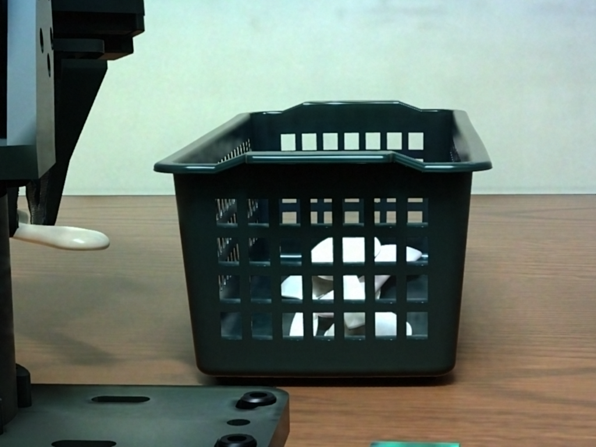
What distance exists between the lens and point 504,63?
1103 millimetres

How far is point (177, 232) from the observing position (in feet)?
3.139

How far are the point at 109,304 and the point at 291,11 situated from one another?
45.3 cm

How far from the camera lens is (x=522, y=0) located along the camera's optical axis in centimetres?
109.4

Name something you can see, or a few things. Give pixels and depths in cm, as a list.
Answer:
- dark basket (234, 314): 66.6 cm

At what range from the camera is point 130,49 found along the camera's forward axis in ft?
2.095

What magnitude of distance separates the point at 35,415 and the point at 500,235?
1.905 feet

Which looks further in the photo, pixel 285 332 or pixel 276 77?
pixel 276 77

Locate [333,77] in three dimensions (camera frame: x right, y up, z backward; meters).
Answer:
(0.027, 0.114, -1.121)

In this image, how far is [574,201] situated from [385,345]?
0.557 metres

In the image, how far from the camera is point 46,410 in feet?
1.244

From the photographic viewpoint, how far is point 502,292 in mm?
735

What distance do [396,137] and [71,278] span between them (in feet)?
1.296

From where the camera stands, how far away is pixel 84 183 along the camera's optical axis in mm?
1159

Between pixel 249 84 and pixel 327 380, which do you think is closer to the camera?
pixel 327 380

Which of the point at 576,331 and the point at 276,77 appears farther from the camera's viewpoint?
the point at 276,77

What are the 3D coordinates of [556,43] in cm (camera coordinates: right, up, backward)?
(19.7, 13.7, -109.6)

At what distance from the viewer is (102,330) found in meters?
0.665
